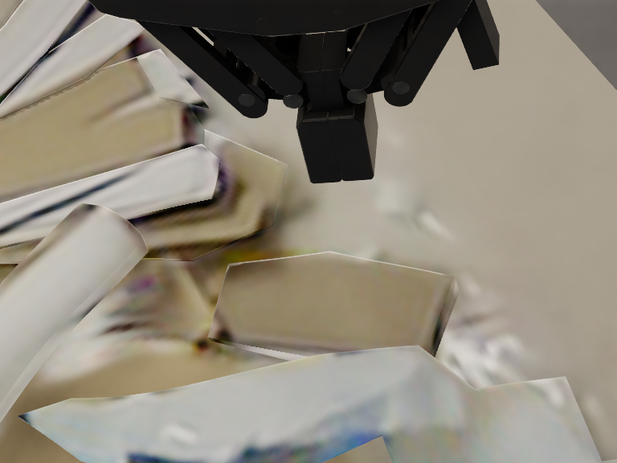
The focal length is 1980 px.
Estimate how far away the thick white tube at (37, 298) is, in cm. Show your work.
Real size: about 2.3 cm
Edge pixels: (9, 274), (72, 329)
Size in pixels = sqrt((72 - 9)^2 + (329 - 274)^2) = 84 px
Depth = focal length * real size / size in pixels = 1980 * 2.3 / 84 = 54.2 cm
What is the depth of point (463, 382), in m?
0.50
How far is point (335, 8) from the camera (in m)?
0.41
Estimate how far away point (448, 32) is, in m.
0.42
